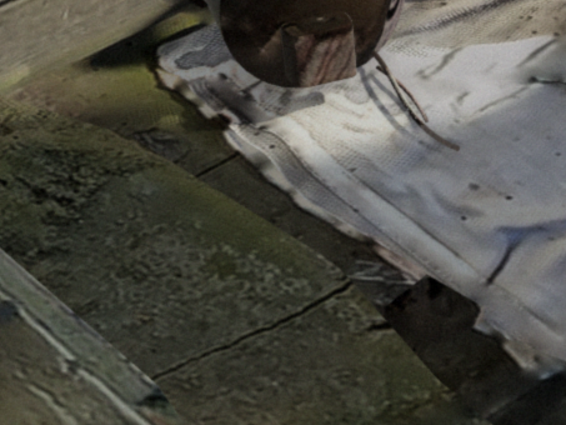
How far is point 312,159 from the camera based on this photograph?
3.310 feet

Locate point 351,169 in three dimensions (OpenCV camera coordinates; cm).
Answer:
(3.9, -2.4, 100.1)

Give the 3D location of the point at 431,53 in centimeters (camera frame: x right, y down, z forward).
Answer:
(9.0, -9.6, 107.8)

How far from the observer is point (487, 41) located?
1082mm

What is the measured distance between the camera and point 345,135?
3.354 ft

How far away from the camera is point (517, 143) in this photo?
100.5cm

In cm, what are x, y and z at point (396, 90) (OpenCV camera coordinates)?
(6.6, -7.0, 103.3)

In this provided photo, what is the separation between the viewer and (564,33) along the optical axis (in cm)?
108.2

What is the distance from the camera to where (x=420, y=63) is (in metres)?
1.071

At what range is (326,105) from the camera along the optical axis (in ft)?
3.416

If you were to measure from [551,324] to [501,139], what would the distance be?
15.3 centimetres

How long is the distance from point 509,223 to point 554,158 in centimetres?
6.0

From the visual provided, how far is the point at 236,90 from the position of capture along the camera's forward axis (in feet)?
3.507

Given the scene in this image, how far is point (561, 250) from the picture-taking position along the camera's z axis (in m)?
0.930
